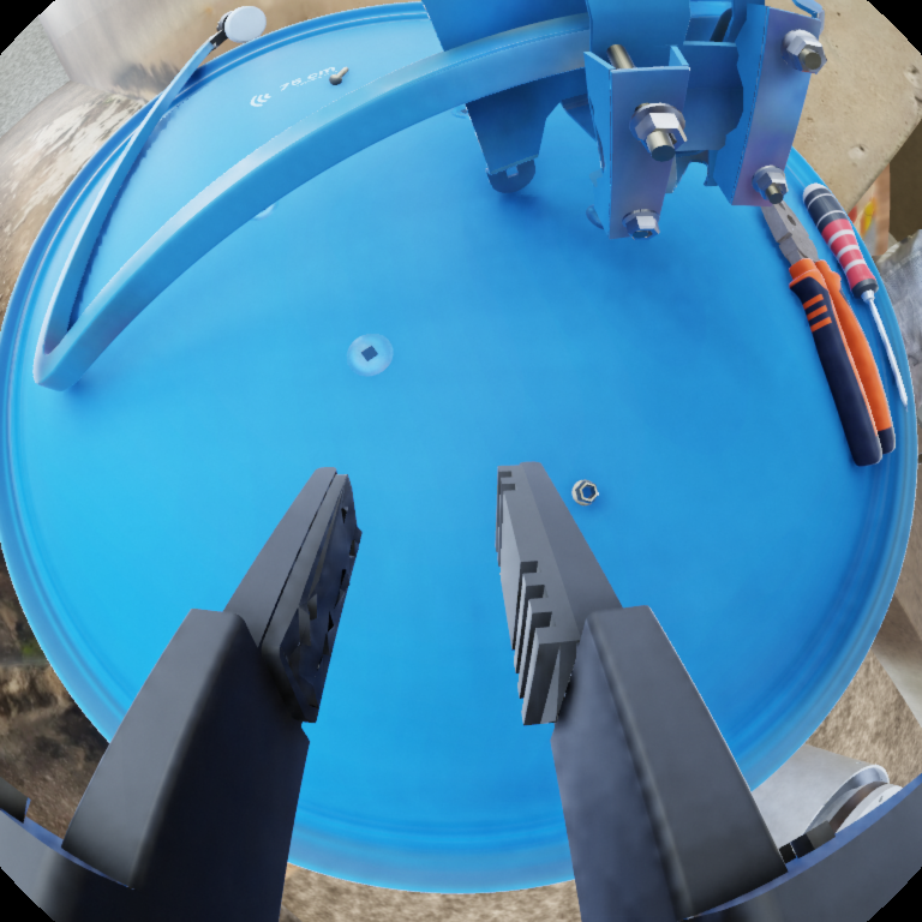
To line the hand up with the metal mounting bracket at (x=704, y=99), how far left or right, and how far up or down?
=> 81 mm right and 102 mm up, roughly.
How much more forward travel do the fingers need to be level with the metal mounting bracket?
=> 56 mm ahead.
How far the fingers are from the surface at (x=319, y=113)?
=> I'd put it at 138 mm.
How far must the end effector move forward until its tips are level with the surface at (x=421, y=576)?
=> That'd be 56 mm.
In the image from the wrist camera, what shift lines the gripper up on the surface at (x=421, y=576)?
=> Adjust 7 mm left and 65 mm down.
Tell me whether the surface at (x=43, y=478) is left or right of the end effector.
=> I'd say left.
How much more must the gripper move forward for its fingers to be level with the surface at (x=43, y=478)?
=> 99 mm more.
